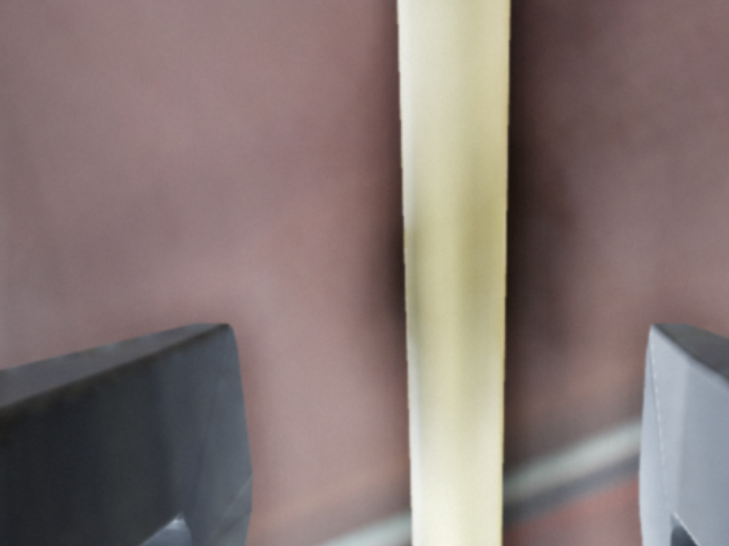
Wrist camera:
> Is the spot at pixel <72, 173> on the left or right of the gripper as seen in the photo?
Left, that's it.
